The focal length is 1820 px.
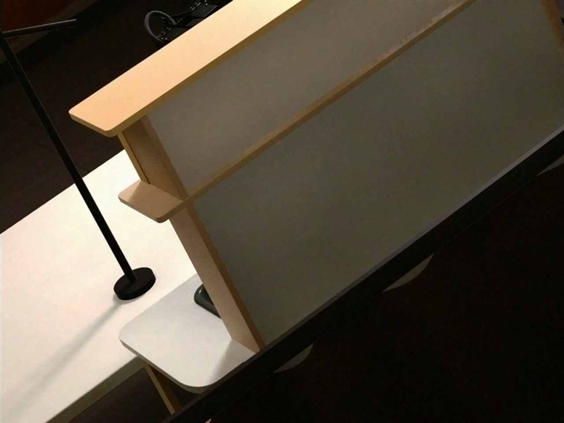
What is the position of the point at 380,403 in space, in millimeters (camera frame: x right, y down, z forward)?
(87, 168, 1594)

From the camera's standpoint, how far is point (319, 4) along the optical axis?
7.608ft

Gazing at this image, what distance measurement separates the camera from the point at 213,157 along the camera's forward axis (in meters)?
2.295

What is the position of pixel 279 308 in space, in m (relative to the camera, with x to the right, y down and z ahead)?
(-0.003, 0.128, 2.412)

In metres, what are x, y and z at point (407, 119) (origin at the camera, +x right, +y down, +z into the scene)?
(0.169, -0.124, 2.439)

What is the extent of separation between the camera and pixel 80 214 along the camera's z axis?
10.630ft

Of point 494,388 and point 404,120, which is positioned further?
point 404,120

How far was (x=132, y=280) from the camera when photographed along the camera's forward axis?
293.0cm

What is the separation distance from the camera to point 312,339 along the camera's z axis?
150.4 cm

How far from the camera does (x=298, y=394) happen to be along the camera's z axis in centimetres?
150.6

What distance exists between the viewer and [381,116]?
7.928ft

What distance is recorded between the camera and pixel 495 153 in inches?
99.67

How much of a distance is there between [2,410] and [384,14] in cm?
89.9

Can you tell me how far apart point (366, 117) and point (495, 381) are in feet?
2.729

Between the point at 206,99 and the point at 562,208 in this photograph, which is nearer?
the point at 562,208

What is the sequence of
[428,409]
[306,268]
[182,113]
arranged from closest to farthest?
[428,409] < [182,113] < [306,268]

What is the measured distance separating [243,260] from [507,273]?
2.556 feet

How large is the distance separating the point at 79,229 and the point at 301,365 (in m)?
1.743

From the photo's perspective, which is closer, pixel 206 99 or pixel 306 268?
pixel 206 99

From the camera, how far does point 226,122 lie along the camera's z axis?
7.519 ft

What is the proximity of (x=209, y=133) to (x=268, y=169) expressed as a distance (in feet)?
0.352

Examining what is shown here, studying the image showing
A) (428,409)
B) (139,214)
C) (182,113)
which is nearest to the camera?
(428,409)

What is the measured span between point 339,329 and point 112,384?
1258 millimetres
